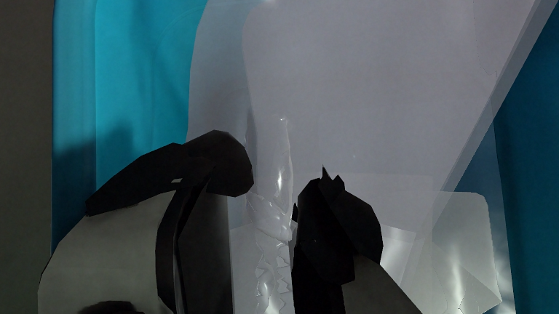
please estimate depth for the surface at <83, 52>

127 mm

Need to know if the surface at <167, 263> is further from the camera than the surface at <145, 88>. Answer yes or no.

No

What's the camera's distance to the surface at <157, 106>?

168 mm

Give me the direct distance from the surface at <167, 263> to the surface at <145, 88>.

89 mm

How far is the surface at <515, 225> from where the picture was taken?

206 mm

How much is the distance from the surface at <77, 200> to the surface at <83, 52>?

33 mm

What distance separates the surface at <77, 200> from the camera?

122 mm

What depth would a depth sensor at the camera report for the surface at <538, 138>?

185 mm

